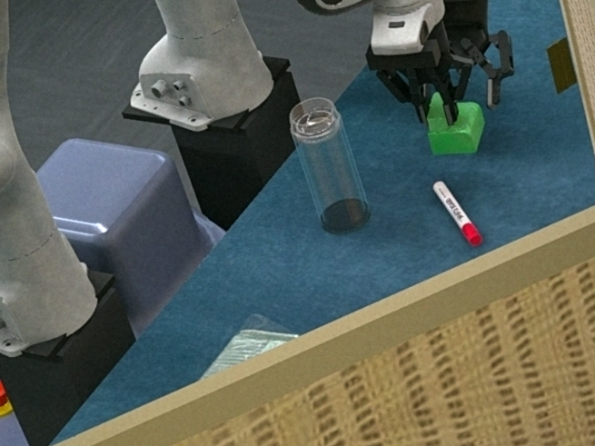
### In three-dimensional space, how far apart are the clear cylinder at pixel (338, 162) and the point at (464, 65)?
roughly 23 cm

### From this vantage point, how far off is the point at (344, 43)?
Somewhere near 519 cm.

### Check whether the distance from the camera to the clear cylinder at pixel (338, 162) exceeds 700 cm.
No.

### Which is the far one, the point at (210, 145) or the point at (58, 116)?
It would be the point at (58, 116).

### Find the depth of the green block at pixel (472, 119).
Around 340 cm.

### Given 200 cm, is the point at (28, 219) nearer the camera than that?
No.

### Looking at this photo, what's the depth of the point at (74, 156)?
That's 377 cm.

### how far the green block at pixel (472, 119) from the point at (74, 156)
They're about 67 cm apart.

